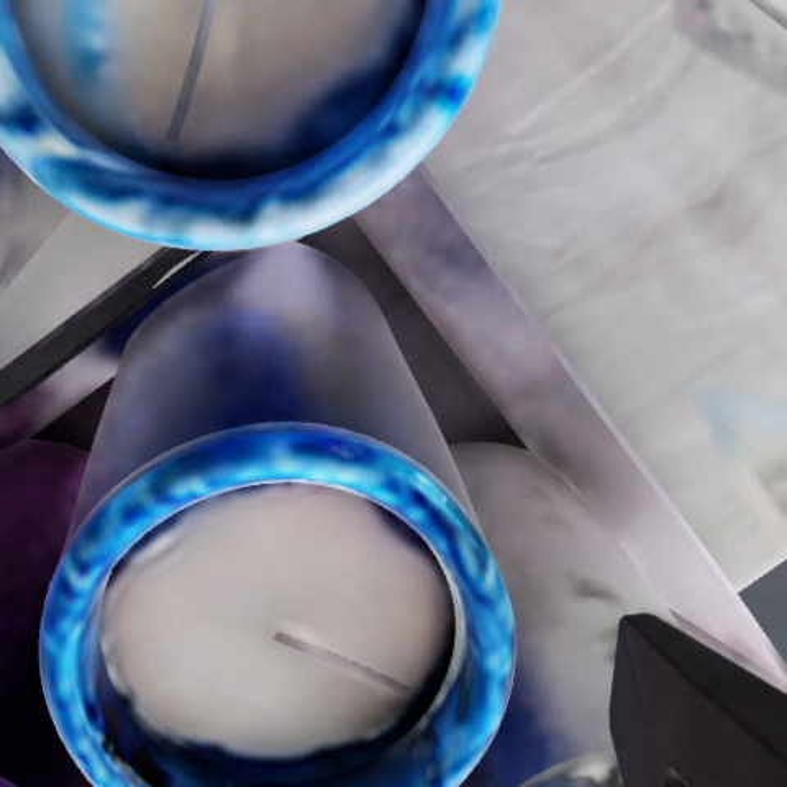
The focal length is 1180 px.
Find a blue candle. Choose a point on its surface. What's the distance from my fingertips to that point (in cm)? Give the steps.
Where the fingertips would meet: pixel (297, 686), depth ≈ 11.4 cm
Blue candle: pixel (343, 514), depth ≈ 12.7 cm
Forward = object depth - fingertip depth = 12.7 - 11.4 = 1.3 cm
Right of the fingertips ≈ 0.5 cm
Down from the fingertips ≈ -1.5 cm
Total distance = √(forward² + right² + down²) = √(1.3² + 0.5² + (-1.5)²) = 2.0 cm
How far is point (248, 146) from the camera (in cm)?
11.8
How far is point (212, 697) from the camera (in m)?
0.14
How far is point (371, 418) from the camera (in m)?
0.13
